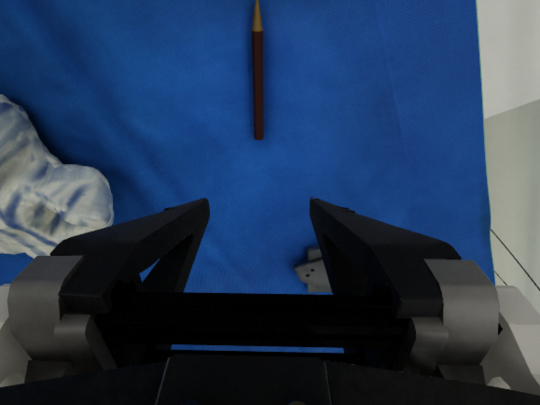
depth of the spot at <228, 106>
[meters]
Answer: approximately 0.222 meters
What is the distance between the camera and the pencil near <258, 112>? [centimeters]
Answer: approximately 21.6 centimeters
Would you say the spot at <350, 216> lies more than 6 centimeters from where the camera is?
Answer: yes
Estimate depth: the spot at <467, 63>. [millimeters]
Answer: approximately 207 millimeters
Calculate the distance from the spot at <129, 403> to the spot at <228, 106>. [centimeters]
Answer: approximately 19.9 centimeters
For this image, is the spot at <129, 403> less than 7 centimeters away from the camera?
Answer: yes
